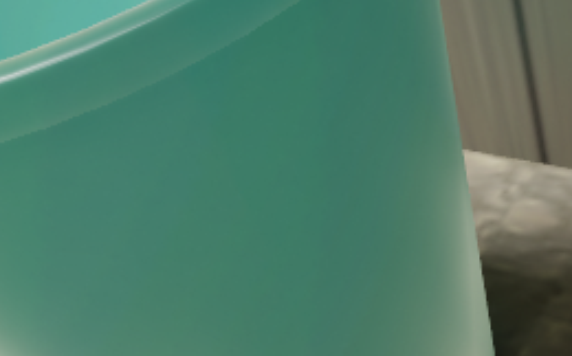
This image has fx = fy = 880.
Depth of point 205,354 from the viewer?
251 mm
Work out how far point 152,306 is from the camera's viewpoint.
235 mm
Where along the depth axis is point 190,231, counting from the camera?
221 mm
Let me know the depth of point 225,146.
210 mm
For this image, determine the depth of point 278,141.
217 mm
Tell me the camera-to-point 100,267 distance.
223 mm
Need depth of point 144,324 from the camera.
239 mm
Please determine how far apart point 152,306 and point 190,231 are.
27 mm
